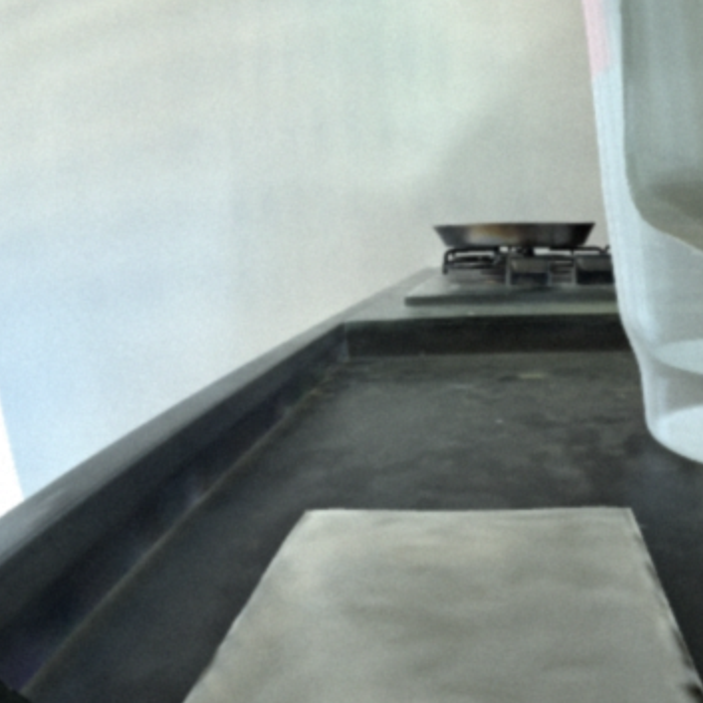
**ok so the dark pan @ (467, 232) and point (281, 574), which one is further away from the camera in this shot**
dark pan @ (467, 232)

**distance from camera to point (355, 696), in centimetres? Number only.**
7.3

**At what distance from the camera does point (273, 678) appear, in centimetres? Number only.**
7.8

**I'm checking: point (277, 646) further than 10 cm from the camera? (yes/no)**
no

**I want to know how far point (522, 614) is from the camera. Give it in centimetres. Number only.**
8.6

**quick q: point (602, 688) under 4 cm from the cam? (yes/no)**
no

